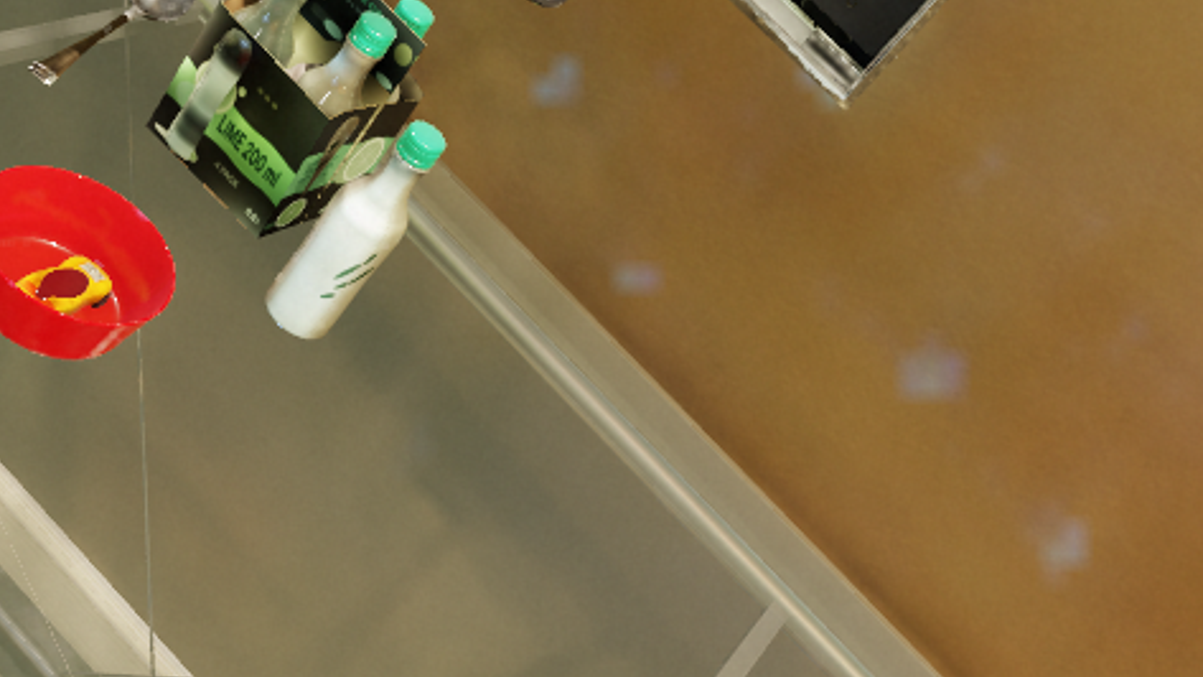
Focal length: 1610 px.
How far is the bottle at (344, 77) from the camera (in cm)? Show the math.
Real size: about 4.6 cm
Edges: (315, 104), (368, 56)
Apparent size = sqrt((368 - 315)^2 + (104 - 56)^2) = 72 px
Depth = focal length * real size / apparent size = 1610 * 4.6 / 72 = 102.9 cm
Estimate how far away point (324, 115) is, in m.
1.011
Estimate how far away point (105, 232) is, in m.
0.952
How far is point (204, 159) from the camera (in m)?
1.071
